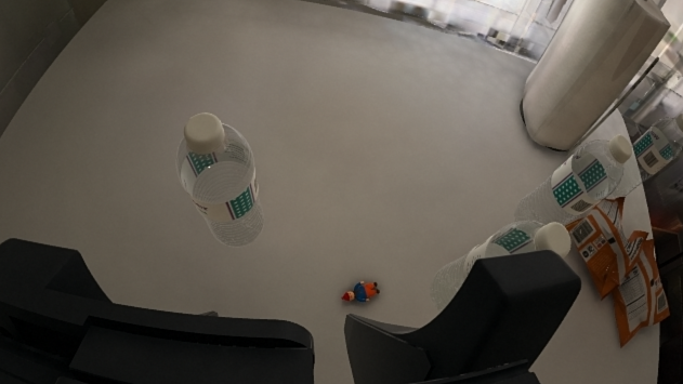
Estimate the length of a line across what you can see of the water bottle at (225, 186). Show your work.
Real size ≈ 5.8 cm
Edge pixels: (191, 199), (256, 175)
Apparent size = √((256 - 191)² + (199 - 175)²) = 69 px
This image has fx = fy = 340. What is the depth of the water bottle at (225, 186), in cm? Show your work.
Distance = focal length × real size / apparent size = 340 × 5.8 / 69 = 28.6 cm
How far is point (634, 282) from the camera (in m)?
0.305
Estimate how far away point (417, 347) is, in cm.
6.9
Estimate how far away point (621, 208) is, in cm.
34.6
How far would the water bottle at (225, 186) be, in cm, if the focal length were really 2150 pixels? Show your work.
Distance = focal length × real size / apparent size = 2150 × 5.8 / 69 = 180.7 cm
